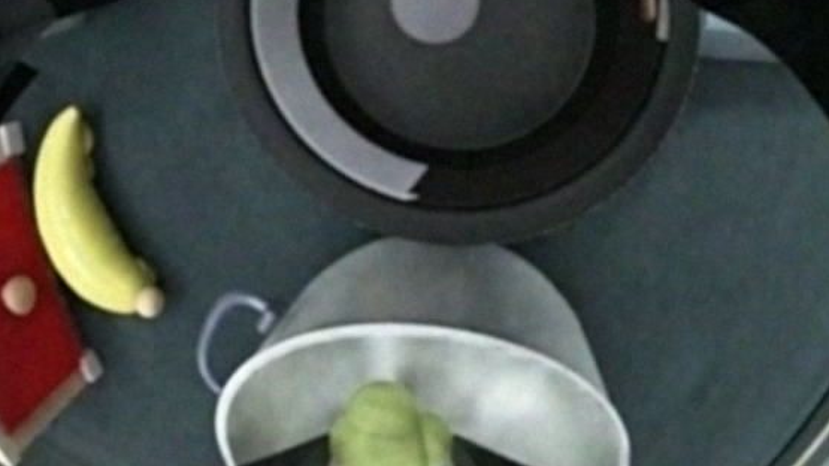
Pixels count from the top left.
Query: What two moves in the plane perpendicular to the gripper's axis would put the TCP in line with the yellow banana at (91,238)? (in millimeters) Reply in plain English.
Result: Aligning the claw with the yellow banana at (91,238) in gripper coordinates takes 119 mm left and 62 mm up.
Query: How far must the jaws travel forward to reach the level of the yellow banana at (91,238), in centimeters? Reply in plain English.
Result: The remaining forward travel before the fingers are even with the yellow banana at (91,238) is 2.4 cm.
